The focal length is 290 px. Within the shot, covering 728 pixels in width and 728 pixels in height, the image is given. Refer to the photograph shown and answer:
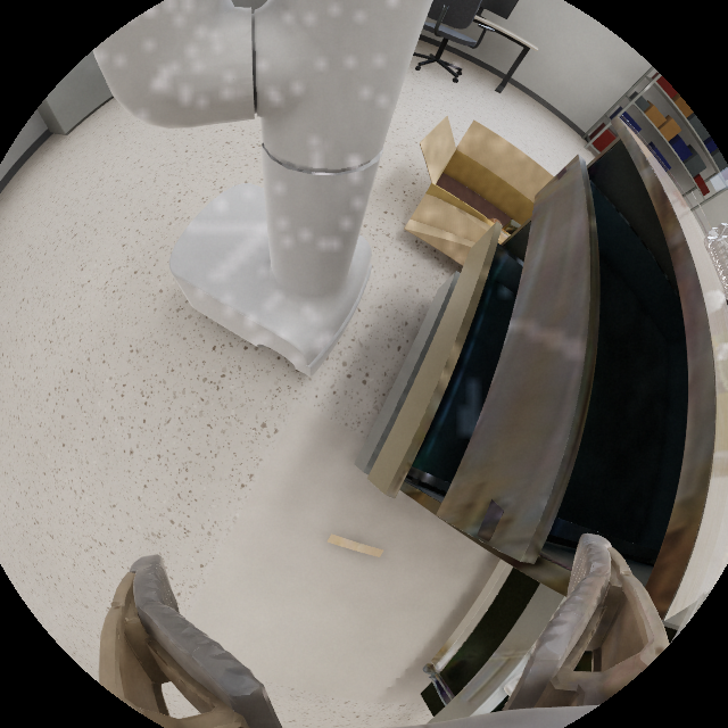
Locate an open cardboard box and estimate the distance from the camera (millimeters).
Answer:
(482, 148), 900 millimeters

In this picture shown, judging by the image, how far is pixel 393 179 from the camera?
1.13 meters

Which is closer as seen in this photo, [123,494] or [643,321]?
[643,321]

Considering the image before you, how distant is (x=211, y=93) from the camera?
0.436ft

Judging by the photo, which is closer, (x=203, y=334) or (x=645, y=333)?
(x=645, y=333)

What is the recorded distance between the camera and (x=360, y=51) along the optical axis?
12.7cm

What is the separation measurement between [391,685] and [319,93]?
1726mm

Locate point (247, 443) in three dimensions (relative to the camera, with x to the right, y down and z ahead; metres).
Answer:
(-0.358, 0.243, 0.806)

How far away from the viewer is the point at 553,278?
11.57 inches

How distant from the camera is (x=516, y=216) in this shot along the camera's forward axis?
109.8cm

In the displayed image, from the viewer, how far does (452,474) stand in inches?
22.26

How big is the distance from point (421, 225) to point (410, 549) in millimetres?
1167

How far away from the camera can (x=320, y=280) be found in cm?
52.1

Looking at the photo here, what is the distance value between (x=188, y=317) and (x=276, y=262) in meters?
0.55

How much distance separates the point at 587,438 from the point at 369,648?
1108mm

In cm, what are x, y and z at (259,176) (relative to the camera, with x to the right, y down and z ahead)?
(-45.0, -81.0, 99.8)

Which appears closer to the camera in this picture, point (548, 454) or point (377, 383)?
point (548, 454)

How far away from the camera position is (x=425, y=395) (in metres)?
0.49
